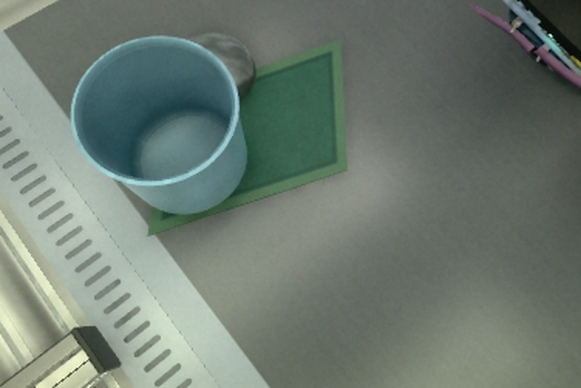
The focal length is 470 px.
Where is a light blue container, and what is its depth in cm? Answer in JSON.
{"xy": [129, 125], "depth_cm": 30.7}
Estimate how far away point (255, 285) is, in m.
0.313
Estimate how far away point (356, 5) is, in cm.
38.5
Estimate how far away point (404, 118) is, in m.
0.360
